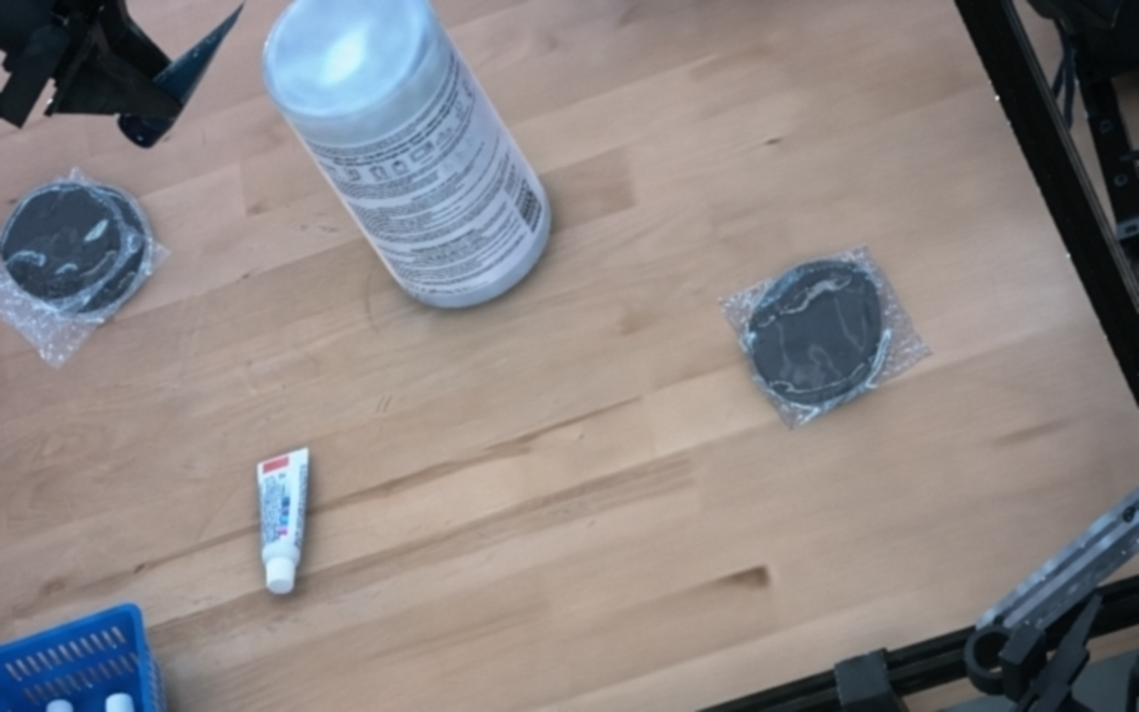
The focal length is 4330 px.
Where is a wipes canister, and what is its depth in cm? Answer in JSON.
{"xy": [456, 200], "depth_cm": 258.7}
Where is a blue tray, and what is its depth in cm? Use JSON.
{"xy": [144, 693], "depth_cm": 252.2}
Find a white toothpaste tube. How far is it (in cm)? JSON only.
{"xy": [275, 512], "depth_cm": 261.7}
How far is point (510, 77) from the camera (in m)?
2.759
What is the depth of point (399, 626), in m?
2.559
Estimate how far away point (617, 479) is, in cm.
256.2
